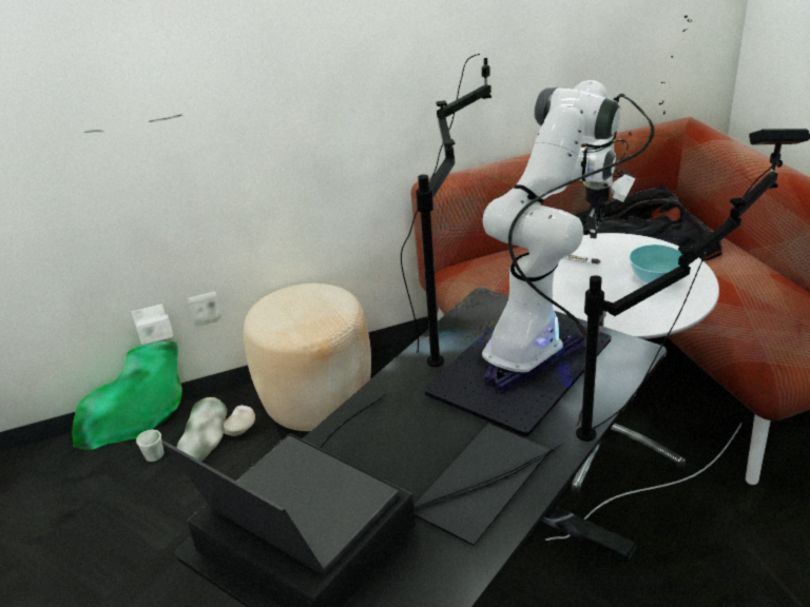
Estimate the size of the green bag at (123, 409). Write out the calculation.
True size ≈ 51.2 cm
Edge pixels: (84, 449), (178, 354)
Size in pixels = √((178 − 84)² + (449 − 354)²) = 134 px
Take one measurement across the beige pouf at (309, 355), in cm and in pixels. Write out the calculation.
True size ≈ 45.8 cm
Edge pixels: (249, 368), (370, 344)
Size in pixels = √((370 − 249)² + (368 − 344)²) = 123 px
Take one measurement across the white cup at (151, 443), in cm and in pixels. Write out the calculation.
True size ≈ 11.9 cm
Edge pixels: (145, 431), (159, 459)
Size in pixels = √((159 − 145)² + (459 − 431)²) = 31 px
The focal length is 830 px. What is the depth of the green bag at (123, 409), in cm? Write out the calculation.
Distance = focal length × true size / size in pixels = 830 × 51.2 / 134 = 317.1 cm
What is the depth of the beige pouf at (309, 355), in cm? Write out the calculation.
Distance = focal length × true size / size in pixels = 830 × 45.8 / 123 = 309.1 cm
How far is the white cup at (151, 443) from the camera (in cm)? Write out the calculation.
Distance = focal length × true size / size in pixels = 830 × 11.9 / 31 = 318.6 cm
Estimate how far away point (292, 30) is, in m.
2.81
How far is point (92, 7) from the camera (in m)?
2.56
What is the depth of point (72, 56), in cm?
261.4
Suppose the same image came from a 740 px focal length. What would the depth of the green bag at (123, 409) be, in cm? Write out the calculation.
Distance = focal length × true size / size in pixels = 740 × 51.2 / 134 = 282.7 cm
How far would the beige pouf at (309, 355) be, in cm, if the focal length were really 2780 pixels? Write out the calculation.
Distance = focal length × true size / size in pixels = 2780 × 45.8 / 123 = 1035.2 cm
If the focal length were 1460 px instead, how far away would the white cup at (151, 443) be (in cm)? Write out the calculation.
Distance = focal length × true size / size in pixels = 1460 × 11.9 / 31 = 560.5 cm
